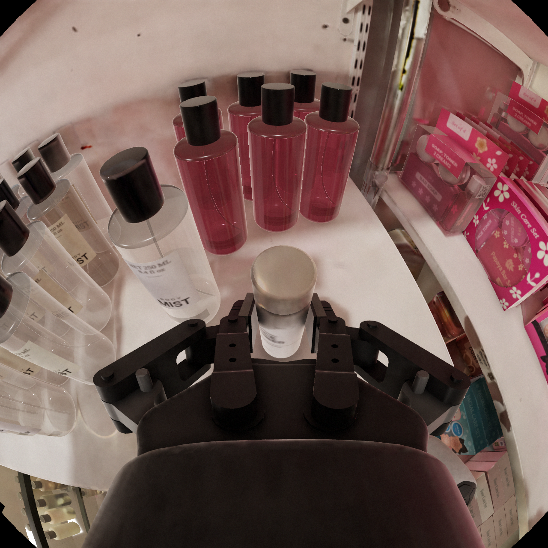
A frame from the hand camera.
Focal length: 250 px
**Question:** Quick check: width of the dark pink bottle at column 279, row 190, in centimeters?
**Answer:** 5.2cm

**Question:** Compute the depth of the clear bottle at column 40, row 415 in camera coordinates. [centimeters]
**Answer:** 11.5cm

